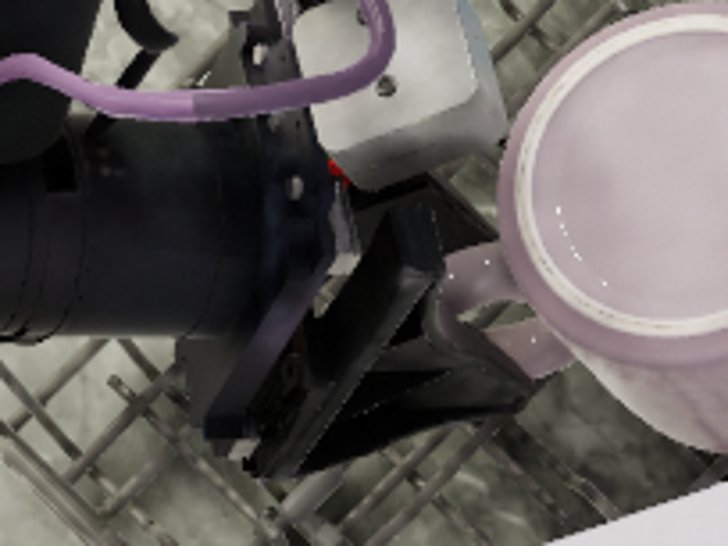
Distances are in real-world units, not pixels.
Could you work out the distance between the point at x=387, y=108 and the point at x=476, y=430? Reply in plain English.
It comes to 0.2 meters.
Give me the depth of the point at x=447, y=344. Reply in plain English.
Roughly 1.4 meters from the viewpoint.
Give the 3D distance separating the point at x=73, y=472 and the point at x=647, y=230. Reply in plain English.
Approximately 0.2 meters.
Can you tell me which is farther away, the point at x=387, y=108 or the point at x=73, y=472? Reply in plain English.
The point at x=73, y=472 is the farther one.
